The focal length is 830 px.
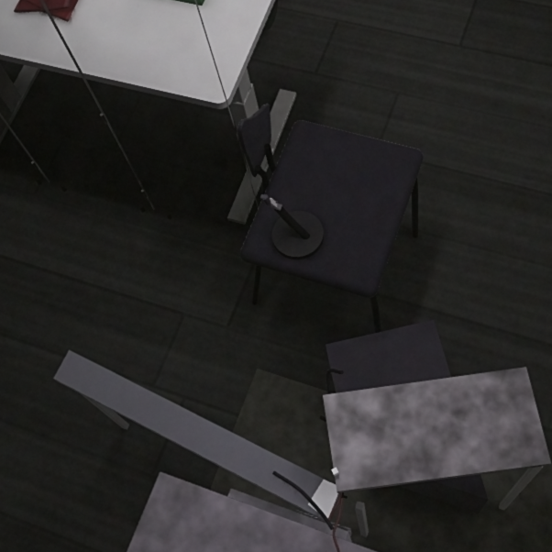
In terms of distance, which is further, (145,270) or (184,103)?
(184,103)

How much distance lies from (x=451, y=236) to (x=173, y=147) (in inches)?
39.85

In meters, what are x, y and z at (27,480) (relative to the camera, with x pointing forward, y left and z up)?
(2.479, 0.742, -0.613)

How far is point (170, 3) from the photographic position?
2.184 m

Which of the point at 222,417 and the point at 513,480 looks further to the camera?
the point at 222,417

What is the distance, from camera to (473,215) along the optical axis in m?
2.655

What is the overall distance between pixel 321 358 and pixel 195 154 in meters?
0.872

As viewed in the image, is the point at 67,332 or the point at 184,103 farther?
the point at 184,103

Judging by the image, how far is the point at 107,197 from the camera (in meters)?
2.849

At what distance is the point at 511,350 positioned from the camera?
8.075ft

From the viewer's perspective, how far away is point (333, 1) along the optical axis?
3.080 m

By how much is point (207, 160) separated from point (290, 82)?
16.56 inches

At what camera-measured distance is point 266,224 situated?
2209 millimetres

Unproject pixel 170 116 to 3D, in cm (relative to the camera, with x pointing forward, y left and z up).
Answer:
(295.6, 37.9, 57.0)

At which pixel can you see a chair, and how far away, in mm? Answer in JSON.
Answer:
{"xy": [333, 180], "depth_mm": 2239}

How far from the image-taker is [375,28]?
300.5 cm

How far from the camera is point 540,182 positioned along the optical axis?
2.674 m

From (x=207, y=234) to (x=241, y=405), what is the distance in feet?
1.967
